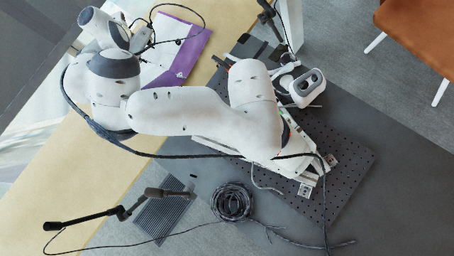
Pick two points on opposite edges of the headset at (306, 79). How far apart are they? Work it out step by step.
True span ≈ 13.7 cm
Endpoints: (288, 96), (318, 69)
Apparent span = √((318 - 288)² + (96 - 69)²) = 40 px
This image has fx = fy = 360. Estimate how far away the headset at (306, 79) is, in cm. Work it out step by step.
Distance = focal length · true span / apparent span = 360 · 13.7 / 40 = 123.3 cm
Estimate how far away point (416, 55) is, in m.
1.624
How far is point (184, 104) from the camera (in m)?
0.757
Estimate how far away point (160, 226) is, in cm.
215.1
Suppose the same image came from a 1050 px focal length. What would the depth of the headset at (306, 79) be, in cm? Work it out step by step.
Distance = focal length · true span / apparent span = 1050 · 13.7 / 40 = 359.6 cm
